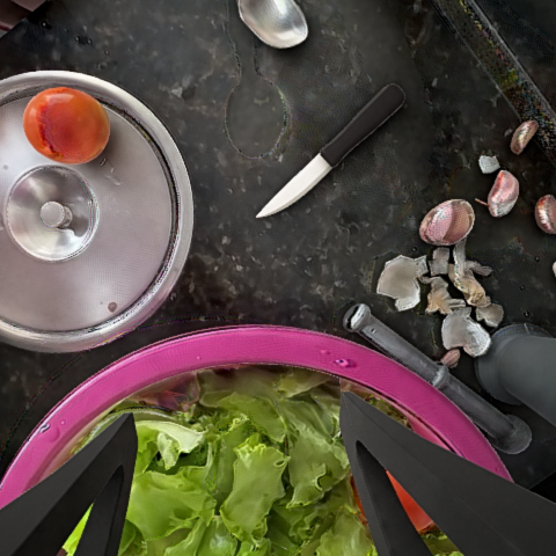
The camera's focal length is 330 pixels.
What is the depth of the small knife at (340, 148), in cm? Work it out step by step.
Physical span ≈ 13.1 cm
Endpoints: (273, 214), (400, 89)
Apparent span = √((400 - 273)² + (214 - 89)²) = 178 px
Depth = focal length · physical span / apparent span = 330 · 13.1 / 178 = 24.3 cm
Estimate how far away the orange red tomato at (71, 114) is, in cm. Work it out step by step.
Physical span ≈ 5.1 cm
Endpoints: (49, 158), (83, 91)
Apparent span = √((83 - 49)² + (158 - 91)²) = 75 px
Depth = focal length · physical span / apparent span = 330 · 5.1 / 75 = 22.4 cm
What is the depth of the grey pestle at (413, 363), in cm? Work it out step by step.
Physical span ≈ 15.9 cm
Endpoints: (345, 313), (526, 446)
Apparent span = √((526 - 345)² + (446 - 313)²) = 225 px
Depth = focal length · physical span / apparent span = 330 · 15.9 / 225 = 23.3 cm
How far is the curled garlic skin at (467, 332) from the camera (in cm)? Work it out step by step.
Physical span ≈ 3.2 cm
Endpoints: (445, 347), (480, 324)
Apparent span = √((480 - 445)² + (347 - 324)²) = 42 px
Depth = focal length · physical span / apparent span = 330 · 3.2 / 42 = 25.1 cm
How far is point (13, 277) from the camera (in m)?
0.26
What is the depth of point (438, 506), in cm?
6.1
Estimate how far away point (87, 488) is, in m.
0.07
